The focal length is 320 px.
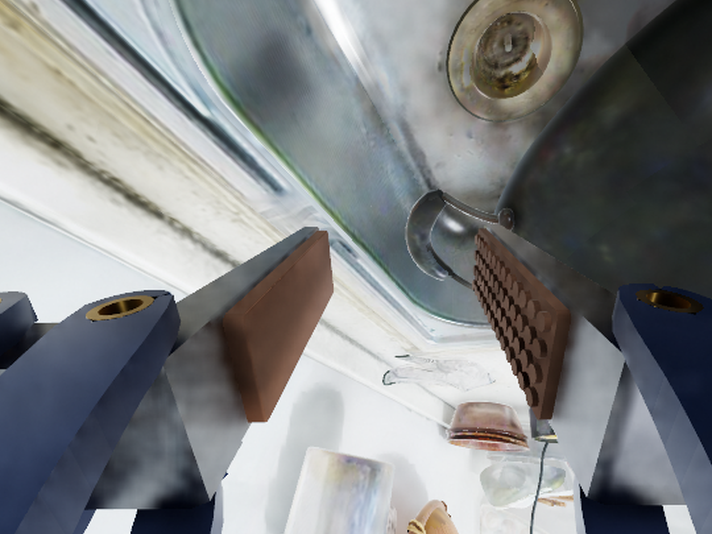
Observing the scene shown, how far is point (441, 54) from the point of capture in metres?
0.269

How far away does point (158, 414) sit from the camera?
0.130 ft

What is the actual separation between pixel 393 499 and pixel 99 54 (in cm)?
57.7

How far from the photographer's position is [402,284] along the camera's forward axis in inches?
12.71

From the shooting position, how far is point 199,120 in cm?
19.5

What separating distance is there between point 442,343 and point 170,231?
1.005ft

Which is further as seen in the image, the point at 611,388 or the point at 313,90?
the point at 313,90

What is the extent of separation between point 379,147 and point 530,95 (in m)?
0.149

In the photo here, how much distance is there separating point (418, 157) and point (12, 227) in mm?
314

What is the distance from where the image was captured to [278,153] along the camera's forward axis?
214mm

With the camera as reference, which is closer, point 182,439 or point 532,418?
point 182,439

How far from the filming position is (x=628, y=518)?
0.034 m

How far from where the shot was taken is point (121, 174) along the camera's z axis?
9.78 inches

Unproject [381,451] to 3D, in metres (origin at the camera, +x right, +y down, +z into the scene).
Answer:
(0.049, 0.281, 0.476)

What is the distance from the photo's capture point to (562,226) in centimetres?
14.0

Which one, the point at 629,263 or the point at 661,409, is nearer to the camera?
the point at 661,409

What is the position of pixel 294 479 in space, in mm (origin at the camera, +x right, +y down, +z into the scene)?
(-56, 225, 346)
